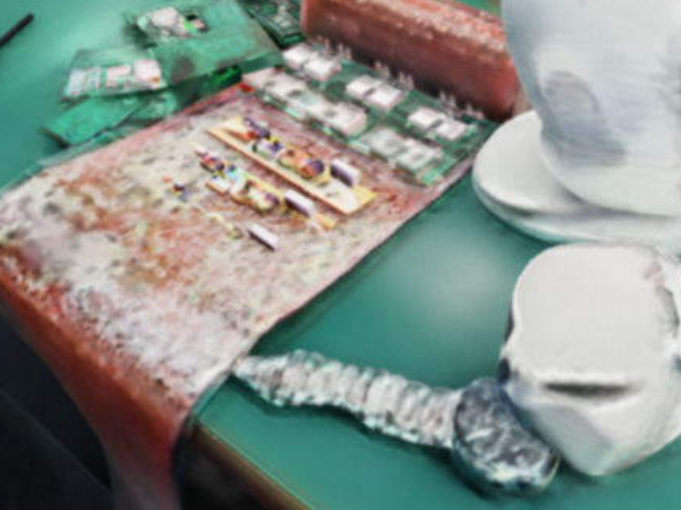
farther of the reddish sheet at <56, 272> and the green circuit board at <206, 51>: green circuit board
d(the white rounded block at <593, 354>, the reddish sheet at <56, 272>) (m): 0.234
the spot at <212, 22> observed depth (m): 0.511
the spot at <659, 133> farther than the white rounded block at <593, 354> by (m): 0.053
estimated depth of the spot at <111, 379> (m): 0.351
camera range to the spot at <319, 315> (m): 0.374
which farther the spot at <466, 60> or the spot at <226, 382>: spot at <466, 60>
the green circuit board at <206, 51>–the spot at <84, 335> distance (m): 0.188
